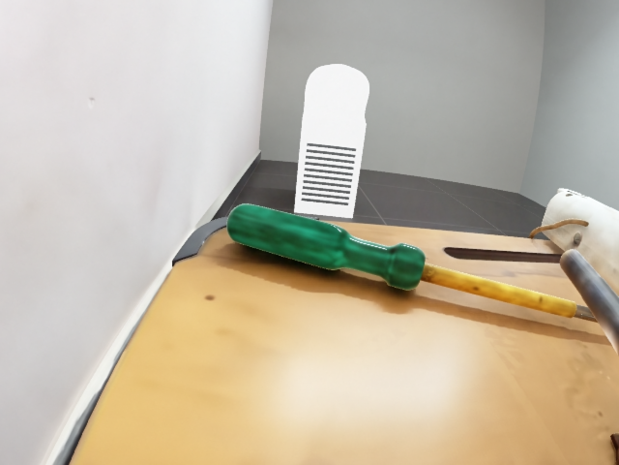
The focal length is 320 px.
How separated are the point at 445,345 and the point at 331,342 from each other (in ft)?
0.148

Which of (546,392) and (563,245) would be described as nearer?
(546,392)

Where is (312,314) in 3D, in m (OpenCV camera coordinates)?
(0.001, 0.032, 0.124)

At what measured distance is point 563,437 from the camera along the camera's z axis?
0.065 metres

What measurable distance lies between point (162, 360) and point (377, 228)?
0.554ft

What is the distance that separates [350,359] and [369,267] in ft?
0.171

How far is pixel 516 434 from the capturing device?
0.070m

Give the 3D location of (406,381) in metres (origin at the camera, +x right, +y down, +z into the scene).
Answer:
(0.032, 0.049, 0.094)

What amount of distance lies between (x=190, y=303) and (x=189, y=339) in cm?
2.2

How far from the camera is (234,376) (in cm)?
9.0

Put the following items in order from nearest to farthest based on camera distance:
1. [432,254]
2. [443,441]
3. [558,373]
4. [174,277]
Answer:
[443,441] → [558,373] → [174,277] → [432,254]

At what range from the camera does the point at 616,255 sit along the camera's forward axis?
0.143 metres

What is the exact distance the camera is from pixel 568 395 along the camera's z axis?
0.265ft

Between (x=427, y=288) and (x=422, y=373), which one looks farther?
(x=427, y=288)

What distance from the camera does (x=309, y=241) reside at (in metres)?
0.147

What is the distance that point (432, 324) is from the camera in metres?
0.123

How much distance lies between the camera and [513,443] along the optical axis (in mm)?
67
